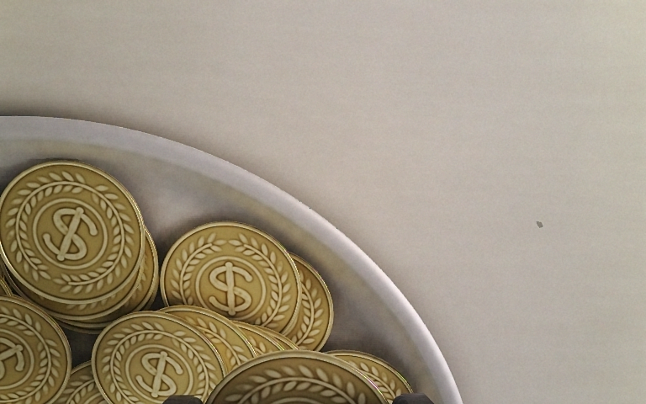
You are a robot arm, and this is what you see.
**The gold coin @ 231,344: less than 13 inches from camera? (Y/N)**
Y

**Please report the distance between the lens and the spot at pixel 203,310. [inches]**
6.1 inches

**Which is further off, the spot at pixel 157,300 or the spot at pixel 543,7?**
the spot at pixel 157,300

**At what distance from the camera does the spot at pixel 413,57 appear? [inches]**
5.8 inches

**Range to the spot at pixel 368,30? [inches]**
5.8 inches

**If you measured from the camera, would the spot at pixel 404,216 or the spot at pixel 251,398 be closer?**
the spot at pixel 251,398

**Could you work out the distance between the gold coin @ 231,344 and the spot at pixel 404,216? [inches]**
2.0 inches

